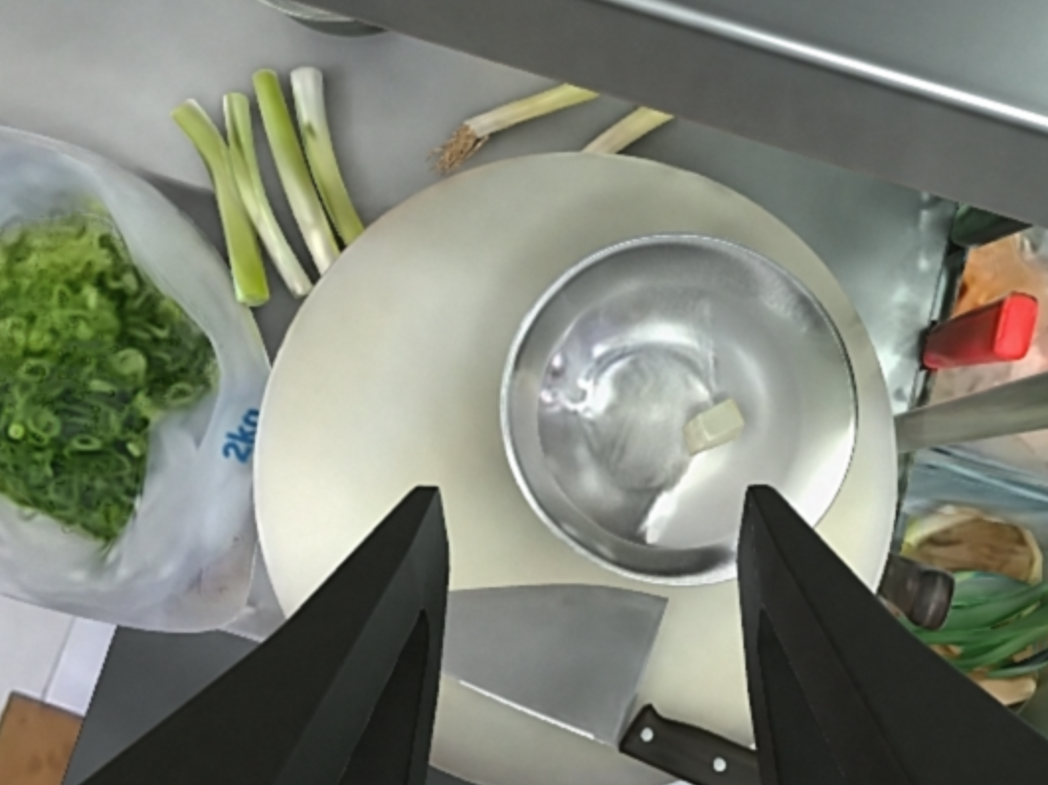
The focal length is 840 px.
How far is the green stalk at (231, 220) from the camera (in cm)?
58.6
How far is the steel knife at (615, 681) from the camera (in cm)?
44.2
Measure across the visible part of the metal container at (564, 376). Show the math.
Actual size ≈ 17.5 cm
Edge pixels: (528, 502), (826, 310)
Apparent size = √((826 − 528)² + (502 − 310)²) = 354 px
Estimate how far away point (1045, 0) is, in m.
0.126
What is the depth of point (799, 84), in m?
0.131
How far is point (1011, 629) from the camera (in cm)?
88.2
